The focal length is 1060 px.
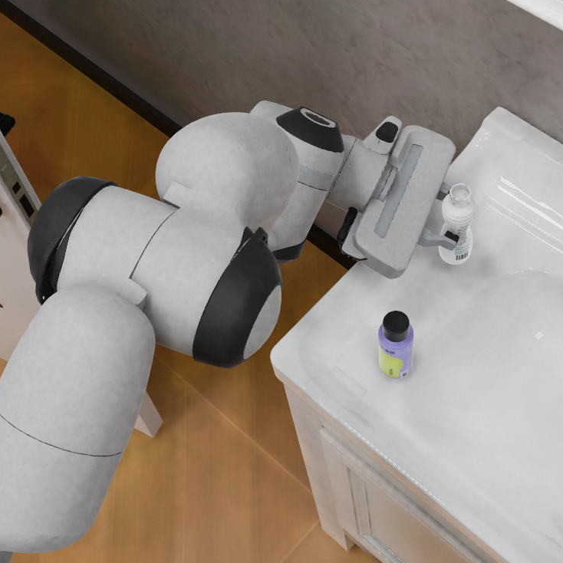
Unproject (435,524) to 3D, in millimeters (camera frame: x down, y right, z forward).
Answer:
(306, 194, 1354)

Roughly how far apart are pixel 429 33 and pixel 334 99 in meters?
0.375

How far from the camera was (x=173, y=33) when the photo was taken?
2.123 metres

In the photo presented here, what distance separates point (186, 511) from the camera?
6.847ft

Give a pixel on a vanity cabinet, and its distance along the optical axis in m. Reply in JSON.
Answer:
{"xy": [372, 517], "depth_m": 1.636}

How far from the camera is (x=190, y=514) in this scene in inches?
82.04

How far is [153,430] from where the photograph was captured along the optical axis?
214.3cm

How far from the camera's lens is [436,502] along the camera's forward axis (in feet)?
4.089

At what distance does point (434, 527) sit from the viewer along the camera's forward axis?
53.24 inches

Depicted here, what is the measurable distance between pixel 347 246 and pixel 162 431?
39.79 inches

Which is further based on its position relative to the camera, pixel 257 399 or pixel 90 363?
pixel 257 399

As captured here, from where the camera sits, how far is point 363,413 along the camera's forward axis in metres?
1.321

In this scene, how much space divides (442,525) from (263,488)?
2.591 feet

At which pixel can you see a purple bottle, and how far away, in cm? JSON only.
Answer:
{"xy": [398, 362], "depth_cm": 130.8}

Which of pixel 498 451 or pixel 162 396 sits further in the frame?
pixel 162 396

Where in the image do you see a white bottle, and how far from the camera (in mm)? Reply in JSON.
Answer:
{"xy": [457, 205], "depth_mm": 1265}

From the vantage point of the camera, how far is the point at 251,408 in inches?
85.66

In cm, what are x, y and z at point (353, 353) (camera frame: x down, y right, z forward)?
(9.3, 9.3, 137.8)

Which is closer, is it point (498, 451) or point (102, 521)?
point (498, 451)

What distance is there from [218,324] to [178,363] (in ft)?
4.696
